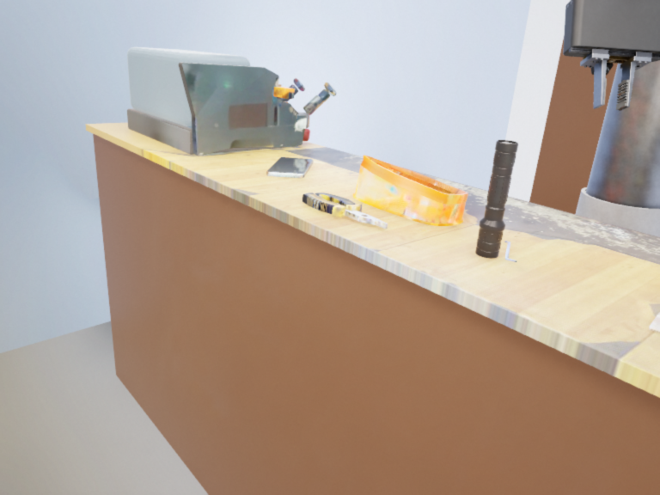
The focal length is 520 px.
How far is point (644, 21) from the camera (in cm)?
74.8
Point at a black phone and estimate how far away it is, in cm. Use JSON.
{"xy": [300, 171], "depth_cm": 103.8}
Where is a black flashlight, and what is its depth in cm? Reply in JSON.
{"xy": [497, 204], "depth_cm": 66.0}
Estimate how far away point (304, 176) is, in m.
1.032
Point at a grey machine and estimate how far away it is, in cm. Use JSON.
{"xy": [226, 97], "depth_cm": 116.3}
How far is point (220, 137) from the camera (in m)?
1.183
